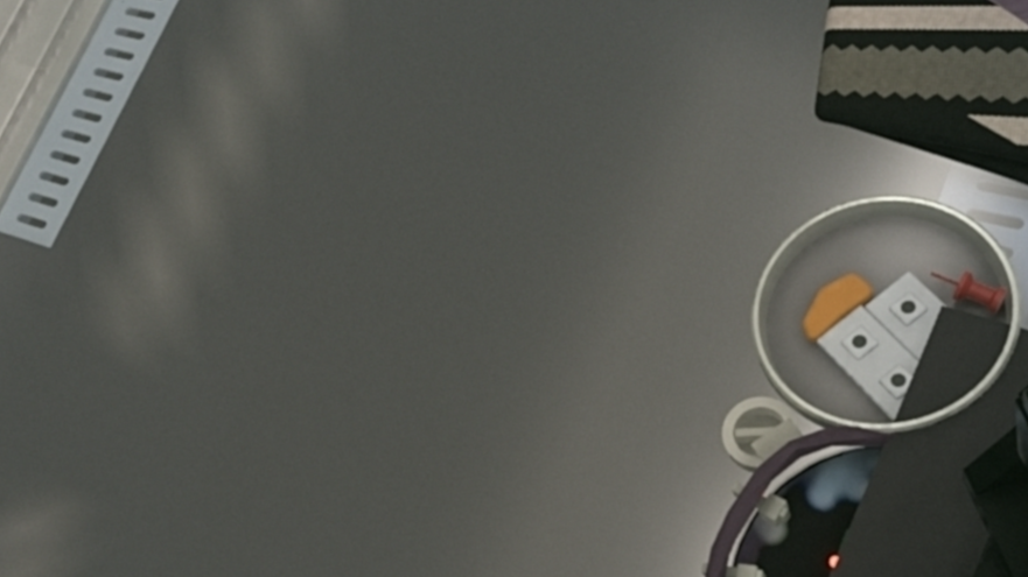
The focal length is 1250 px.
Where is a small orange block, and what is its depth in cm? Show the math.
Location: (838, 297)
Opposite edges: (804, 326), (864, 279)
Size in the image = sqrt((864 - 804)^2 + (326 - 279)^2) = 76 px
Physical size: about 2.4 cm
Distance from the camera = focal length * physical size / size in the image = 1250 * 2.4 / 76 = 39.5 cm
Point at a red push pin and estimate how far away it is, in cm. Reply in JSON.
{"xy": [991, 295], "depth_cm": 38.9}
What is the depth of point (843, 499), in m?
0.40
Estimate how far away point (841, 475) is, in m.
0.40
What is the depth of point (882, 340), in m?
0.40
